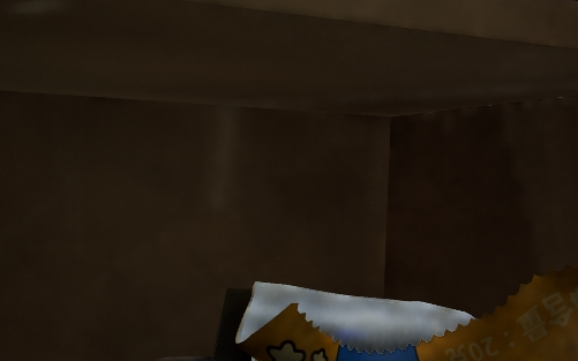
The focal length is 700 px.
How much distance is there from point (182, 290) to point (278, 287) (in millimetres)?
342

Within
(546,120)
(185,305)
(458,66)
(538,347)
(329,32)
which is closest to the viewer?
(538,347)

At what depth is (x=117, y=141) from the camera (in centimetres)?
46.1

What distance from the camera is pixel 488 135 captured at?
41.6 centimetres

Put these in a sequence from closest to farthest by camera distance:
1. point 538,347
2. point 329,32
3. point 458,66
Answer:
1. point 538,347
2. point 329,32
3. point 458,66

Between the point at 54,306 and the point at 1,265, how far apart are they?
41mm

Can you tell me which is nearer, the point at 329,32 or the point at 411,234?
the point at 329,32

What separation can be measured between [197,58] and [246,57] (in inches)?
0.82

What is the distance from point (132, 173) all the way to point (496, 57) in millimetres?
284

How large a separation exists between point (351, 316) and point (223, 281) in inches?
13.93

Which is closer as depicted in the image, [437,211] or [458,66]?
[458,66]

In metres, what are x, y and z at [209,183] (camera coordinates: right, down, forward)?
(-0.055, 0.002, 0.483)

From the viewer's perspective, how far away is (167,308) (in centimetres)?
47.5

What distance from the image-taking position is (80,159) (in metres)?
0.453

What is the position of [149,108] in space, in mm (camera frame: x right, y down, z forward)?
(-93, -48, 467)

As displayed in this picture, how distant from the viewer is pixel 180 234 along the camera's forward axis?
1.565ft

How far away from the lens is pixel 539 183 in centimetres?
37.3

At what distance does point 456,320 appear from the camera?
0.466ft

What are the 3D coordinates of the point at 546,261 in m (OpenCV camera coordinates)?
(0.137, 0.043, 0.366)

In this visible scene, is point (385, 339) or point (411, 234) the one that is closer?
point (385, 339)

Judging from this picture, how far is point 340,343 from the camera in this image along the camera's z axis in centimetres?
13.8

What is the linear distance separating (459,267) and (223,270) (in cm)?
16.2

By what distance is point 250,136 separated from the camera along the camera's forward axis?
1.616 ft
